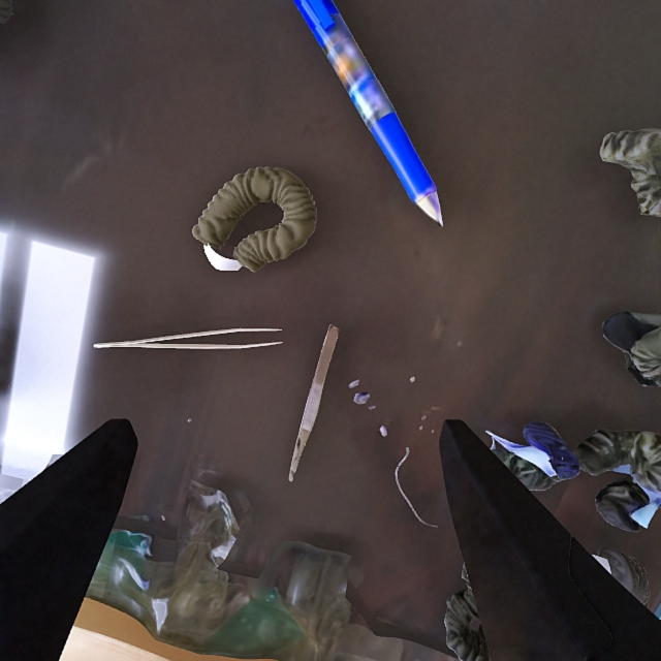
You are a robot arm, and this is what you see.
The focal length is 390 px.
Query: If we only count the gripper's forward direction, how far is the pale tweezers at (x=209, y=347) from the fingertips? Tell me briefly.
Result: About 9.8 cm along the axis.
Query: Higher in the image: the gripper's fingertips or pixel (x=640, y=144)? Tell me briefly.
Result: In the image, pixel (x=640, y=144) appears higher than the gripper's fingertips.
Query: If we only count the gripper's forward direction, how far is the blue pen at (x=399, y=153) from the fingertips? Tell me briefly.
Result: About 13.5 cm along the axis.
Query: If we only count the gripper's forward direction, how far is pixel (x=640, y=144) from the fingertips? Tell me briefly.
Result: About 12.4 cm along the axis.
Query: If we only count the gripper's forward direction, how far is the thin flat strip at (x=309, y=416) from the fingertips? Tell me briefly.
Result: About 8.4 cm along the axis.
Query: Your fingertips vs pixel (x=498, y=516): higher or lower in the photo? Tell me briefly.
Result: The fingertips are higher in the photo.
